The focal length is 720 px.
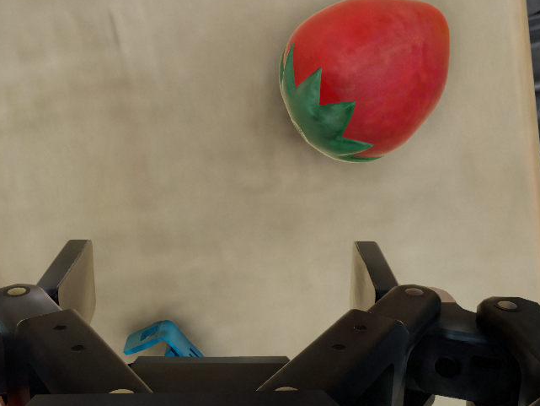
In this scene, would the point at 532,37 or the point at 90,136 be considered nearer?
the point at 90,136

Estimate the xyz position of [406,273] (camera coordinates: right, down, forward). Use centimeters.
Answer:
(4.6, 2.4, 24.3)

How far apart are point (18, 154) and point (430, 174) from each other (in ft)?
0.434

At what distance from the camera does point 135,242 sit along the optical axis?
0.236m

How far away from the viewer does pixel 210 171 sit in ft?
0.757

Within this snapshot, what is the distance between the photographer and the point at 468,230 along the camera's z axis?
24.0cm

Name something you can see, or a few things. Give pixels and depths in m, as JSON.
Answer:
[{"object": "strawberry", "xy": [359, 115], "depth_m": 0.185}, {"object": "blue clip", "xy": [177, 346], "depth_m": 0.232}]

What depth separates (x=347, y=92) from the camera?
18.3 cm

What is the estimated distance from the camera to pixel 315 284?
0.242 meters

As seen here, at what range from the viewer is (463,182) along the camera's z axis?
23.5 cm

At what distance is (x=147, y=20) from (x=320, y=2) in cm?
5.3

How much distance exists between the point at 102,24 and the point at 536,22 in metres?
1.083

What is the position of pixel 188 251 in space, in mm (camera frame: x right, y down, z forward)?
(-27, 16, 237)

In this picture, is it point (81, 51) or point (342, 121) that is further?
point (81, 51)

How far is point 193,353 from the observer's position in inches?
9.46

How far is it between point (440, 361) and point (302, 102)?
7.6 cm

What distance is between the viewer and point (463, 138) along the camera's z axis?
0.759ft

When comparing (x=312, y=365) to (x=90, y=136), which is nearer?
(x=312, y=365)
